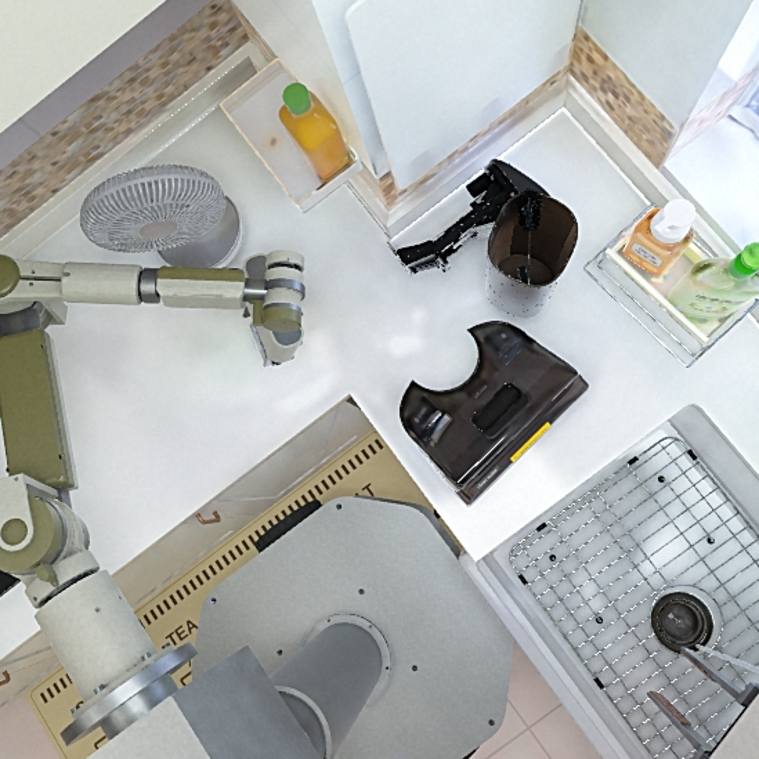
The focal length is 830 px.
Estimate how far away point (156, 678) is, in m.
0.874
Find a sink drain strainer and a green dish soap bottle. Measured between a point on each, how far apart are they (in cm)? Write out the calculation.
Sink drain strainer: pixel (683, 620), depth ≈ 150.8 cm
Green dish soap bottle: pixel (700, 285), depth ≈ 108.9 cm
Offset in the image plane ≈ 59.2 cm
Depth offset = 150.8 - 108.9 = 41.9 cm
Total distance = √(offset in the image plane² + depth offset²) = √(59.2² + 41.9²) = 72.5 cm
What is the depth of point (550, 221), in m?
1.192
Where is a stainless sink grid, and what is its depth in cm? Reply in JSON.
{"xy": [629, 463], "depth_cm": 150.1}
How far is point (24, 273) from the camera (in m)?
1.070
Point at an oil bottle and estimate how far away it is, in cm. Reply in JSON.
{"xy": [306, 129], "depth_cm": 109.3}
